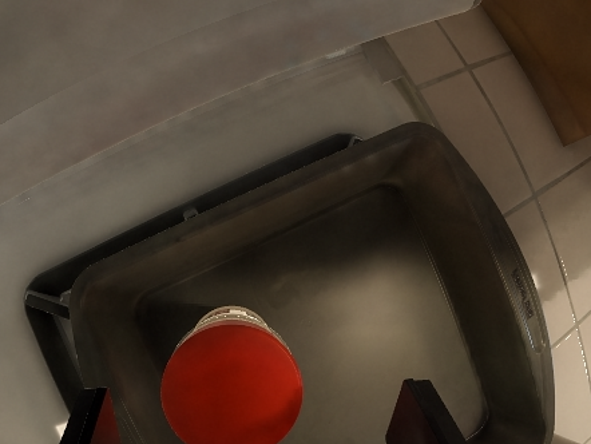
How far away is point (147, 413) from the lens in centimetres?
18.8

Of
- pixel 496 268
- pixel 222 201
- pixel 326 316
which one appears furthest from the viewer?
pixel 222 201

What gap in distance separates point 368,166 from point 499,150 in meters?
0.142

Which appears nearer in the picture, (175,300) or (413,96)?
(175,300)

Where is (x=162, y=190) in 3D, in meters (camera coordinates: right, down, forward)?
(-0.087, -0.021, 0.267)

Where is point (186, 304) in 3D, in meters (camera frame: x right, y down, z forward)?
(-0.061, 0.047, 0.229)

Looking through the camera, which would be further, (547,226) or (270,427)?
(547,226)

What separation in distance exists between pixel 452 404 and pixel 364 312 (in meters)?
0.089

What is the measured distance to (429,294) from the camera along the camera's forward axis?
252mm

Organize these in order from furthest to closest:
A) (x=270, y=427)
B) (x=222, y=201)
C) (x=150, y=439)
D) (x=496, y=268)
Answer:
(x=222, y=201) > (x=496, y=268) > (x=150, y=439) > (x=270, y=427)

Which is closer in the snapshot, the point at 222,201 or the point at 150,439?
the point at 150,439

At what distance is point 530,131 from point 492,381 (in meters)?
0.196

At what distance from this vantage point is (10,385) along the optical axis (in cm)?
22.8

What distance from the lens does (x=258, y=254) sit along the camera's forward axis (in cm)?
24.0

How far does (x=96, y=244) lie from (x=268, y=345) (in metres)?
0.182

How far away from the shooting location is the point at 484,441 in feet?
0.768

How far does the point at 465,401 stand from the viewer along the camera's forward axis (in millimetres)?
245

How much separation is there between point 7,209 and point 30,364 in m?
0.110

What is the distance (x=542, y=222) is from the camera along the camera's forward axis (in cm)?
29.6

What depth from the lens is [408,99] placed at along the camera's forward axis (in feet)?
1.009

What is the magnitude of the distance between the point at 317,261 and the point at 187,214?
0.268 ft

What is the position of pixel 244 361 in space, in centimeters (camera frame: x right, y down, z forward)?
(-1.5, 4.2, 12.1)

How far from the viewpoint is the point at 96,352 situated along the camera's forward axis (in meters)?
0.176
